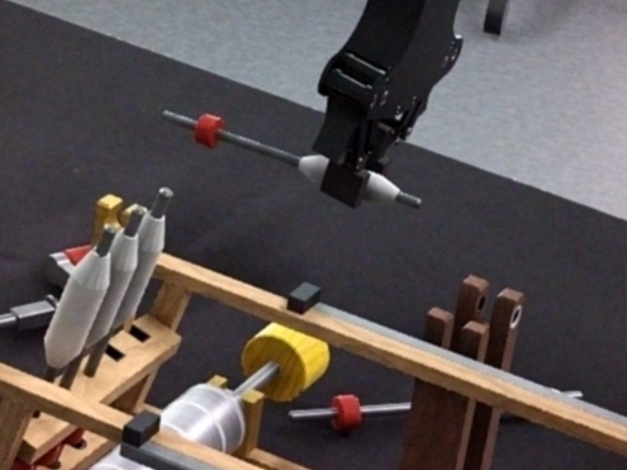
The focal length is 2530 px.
What distance separates the spindle near (202, 129) from the camera? Use m. Answer: Roughly 1.1 m.
I'd like to know the distance between the spot at pixel (478, 156) and the spot at pixel (120, 152). Use m. Answer: Around 1.9 m, point to point.
From where this photo was taken, how far away is the spot at pixel (65, 31)? Use m. Answer: Estimated at 1.4 m.
Camera-to-spot at pixel (191, 235) range? Use m. Answer: 1.2 m from the camera.
is the spot at pixel (435, 177) further away than 1.6 m from cam Answer: no
Is the spot at pixel (570, 193) at less than 4 m from the camera? Answer: yes
Tell me the distance from the viewpoint to the spot at pixel (120, 152). Use m. Answer: Close to 1.2 m.
